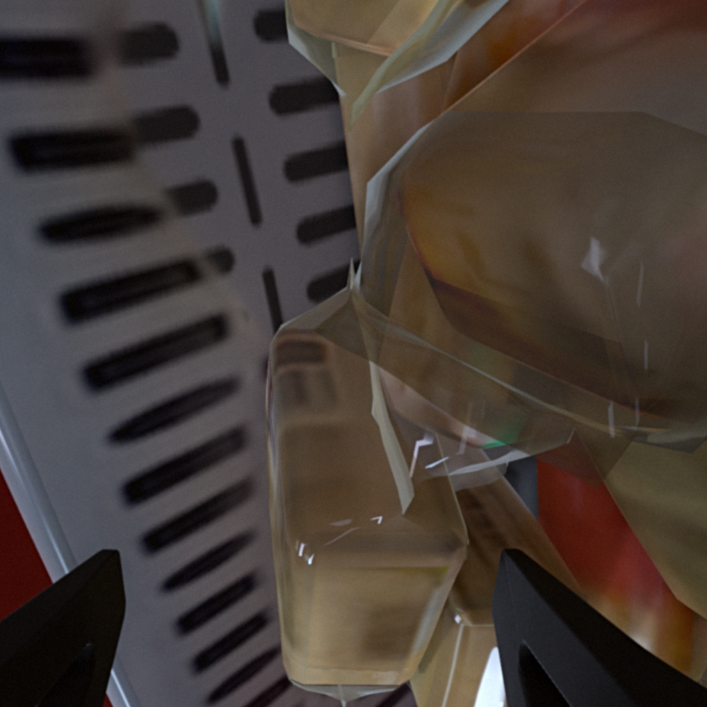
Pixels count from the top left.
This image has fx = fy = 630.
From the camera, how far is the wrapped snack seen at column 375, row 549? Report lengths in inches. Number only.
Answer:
3.6
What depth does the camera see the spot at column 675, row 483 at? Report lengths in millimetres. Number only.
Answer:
88
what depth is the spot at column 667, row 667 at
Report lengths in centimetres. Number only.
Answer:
7.2
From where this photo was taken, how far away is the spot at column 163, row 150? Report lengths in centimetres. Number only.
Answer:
12.5
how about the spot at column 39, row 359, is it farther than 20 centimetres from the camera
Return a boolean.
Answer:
false
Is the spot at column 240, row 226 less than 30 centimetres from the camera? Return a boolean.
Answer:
true
